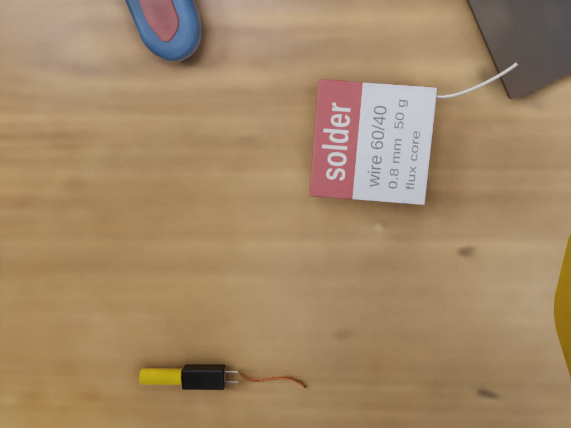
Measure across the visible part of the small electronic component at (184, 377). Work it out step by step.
Actual span ≈ 3.3 cm
Opposite edges: (139, 377), (226, 377)
Apparent span = 226 - 139 = 87 px
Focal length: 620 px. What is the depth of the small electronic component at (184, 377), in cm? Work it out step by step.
Depth = focal length × actual span / apparent span = 620 × 3.3 / 87 = 23.5 cm
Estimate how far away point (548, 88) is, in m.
0.212
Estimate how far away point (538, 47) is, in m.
0.207
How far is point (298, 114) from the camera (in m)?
0.219
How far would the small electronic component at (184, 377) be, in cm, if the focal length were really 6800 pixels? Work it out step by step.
Depth = focal length × actual span / apparent span = 6800 × 3.3 / 87 = 257.9 cm
